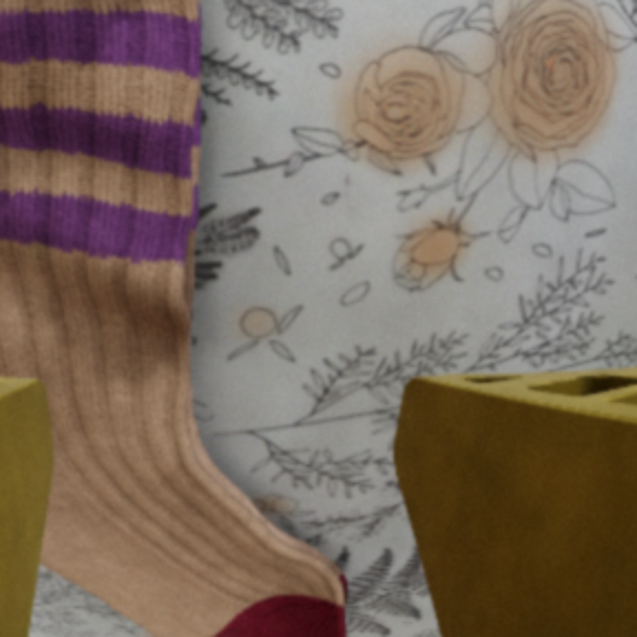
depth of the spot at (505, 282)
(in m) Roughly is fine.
~0.15 meters

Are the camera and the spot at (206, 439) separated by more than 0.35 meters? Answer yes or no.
No

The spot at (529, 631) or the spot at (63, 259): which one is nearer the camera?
The spot at (529, 631)

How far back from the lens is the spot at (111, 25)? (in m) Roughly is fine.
~0.09 meters

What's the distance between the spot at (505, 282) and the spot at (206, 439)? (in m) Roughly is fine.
~0.10 meters

